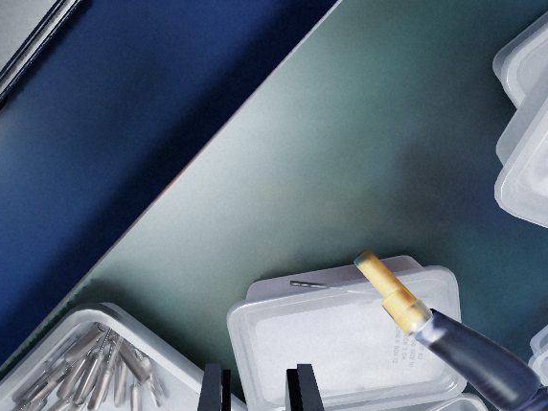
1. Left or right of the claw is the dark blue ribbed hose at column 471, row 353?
right
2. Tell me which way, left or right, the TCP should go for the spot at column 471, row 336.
right
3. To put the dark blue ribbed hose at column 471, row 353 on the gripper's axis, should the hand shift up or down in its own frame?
down
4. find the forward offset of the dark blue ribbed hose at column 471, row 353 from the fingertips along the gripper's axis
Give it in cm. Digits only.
13.4
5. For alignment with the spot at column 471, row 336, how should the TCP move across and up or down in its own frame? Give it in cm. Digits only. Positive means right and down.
[12.7, 8.2]
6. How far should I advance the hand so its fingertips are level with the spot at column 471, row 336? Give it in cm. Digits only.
14.0
